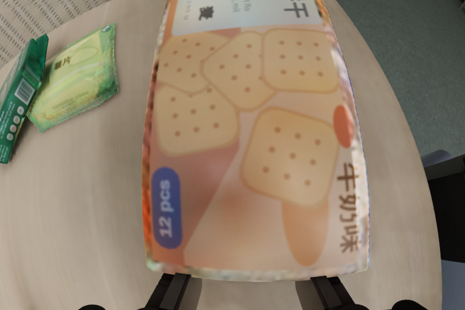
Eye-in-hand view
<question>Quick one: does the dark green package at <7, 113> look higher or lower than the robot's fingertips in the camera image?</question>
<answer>In the camera image, the dark green package at <7, 113> appears higher than the robot's fingertips.</answer>
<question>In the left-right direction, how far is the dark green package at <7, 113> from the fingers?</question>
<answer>About 28.0 centimetres left, I think.</answer>
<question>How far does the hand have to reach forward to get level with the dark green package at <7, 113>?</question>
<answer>5.8 centimetres in the pointing direction.</answer>
